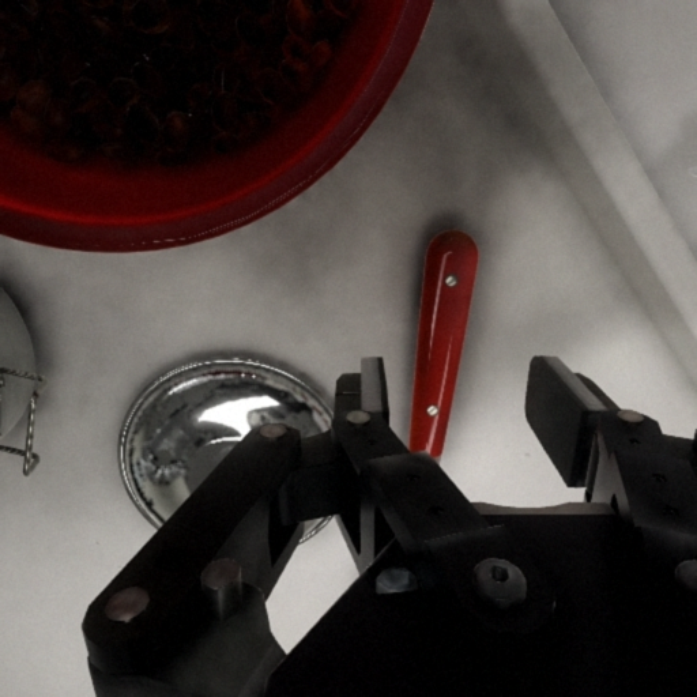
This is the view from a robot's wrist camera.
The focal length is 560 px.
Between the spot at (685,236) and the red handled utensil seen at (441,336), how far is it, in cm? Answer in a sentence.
The spot at (685,236) lies at a distance from the red handled utensil seen at (441,336) of about 9.9 centimeters.
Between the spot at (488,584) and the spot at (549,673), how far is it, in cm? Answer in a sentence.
The spot at (488,584) lies at a distance from the spot at (549,673) of about 1.3 centimeters.
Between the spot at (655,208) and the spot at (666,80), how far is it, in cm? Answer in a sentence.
The spot at (655,208) lies at a distance from the spot at (666,80) of about 4.9 centimeters.
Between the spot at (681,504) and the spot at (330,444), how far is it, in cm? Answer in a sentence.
The spot at (681,504) lies at a distance from the spot at (330,444) of about 6.7 centimeters.
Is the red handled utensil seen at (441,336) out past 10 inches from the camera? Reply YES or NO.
NO
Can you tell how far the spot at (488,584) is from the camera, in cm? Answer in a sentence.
The spot at (488,584) appears at a camera distance of 6.7 centimeters.
